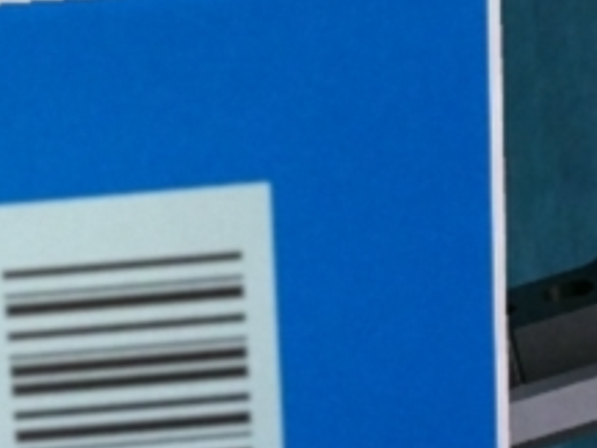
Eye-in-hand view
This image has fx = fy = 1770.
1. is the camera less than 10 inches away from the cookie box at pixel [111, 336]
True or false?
true
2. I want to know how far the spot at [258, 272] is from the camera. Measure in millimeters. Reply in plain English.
The spot at [258, 272] is at a depth of 124 millimeters.
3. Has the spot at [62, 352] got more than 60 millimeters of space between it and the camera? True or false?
true
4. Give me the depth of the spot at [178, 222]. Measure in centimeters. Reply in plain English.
The distance from the camera to the spot at [178, 222] is 12 centimeters.
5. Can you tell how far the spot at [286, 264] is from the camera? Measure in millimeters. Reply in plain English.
The spot at [286, 264] appears at a camera distance of 124 millimeters.
